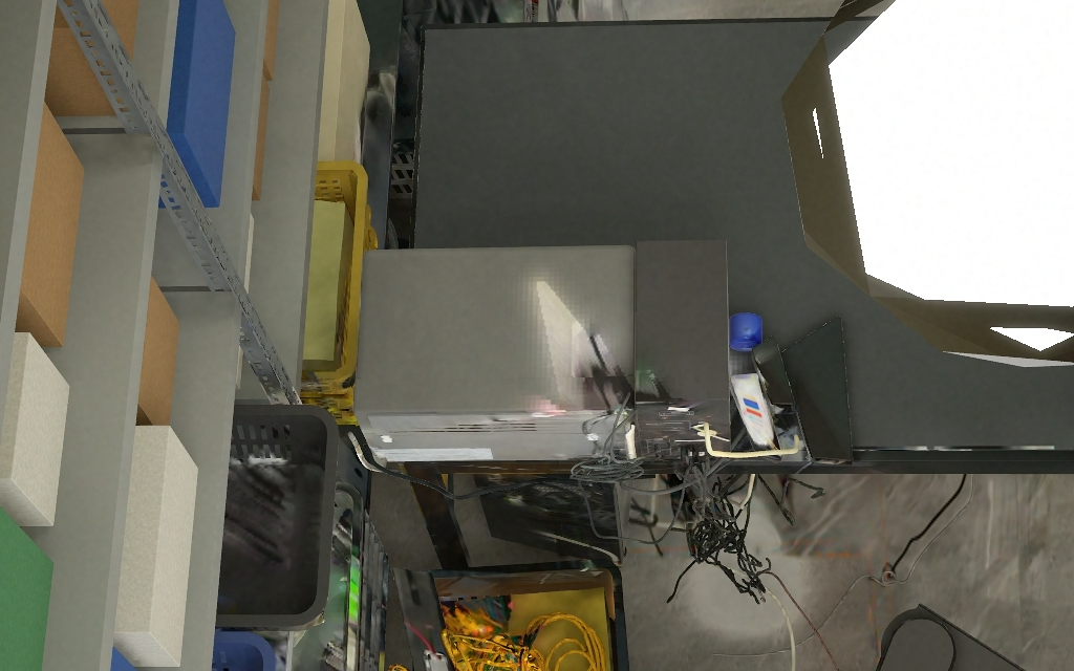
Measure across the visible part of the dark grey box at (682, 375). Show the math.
Real size ≈ 30.4 cm
Edge pixels: (680, 240), (684, 466)
Size in the image = √((684 - 680)² + (466 - 240)²) = 226 px
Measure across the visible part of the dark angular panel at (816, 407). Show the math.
Real size ≈ 18.7 cm
Edge pixels: (811, 333), (821, 463)
Size in the image = √((821 - 811)² + (463 - 333)²) = 130 px
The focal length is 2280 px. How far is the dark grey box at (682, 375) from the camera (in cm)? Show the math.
Depth = focal length × real size / size in the image = 2280 × 30.4 / 226 = 306.7 cm
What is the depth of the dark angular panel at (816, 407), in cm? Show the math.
Depth = focal length × real size / size in the image = 2280 × 18.7 / 130 = 328.0 cm
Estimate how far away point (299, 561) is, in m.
2.984
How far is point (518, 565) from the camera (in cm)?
338.6
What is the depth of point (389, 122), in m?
3.748
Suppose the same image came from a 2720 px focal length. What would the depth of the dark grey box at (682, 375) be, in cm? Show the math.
Depth = focal length × real size / size in the image = 2720 × 30.4 / 226 = 365.9 cm
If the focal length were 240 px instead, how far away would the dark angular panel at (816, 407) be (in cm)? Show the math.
Depth = focal length × real size / size in the image = 240 × 18.7 / 130 = 34.5 cm
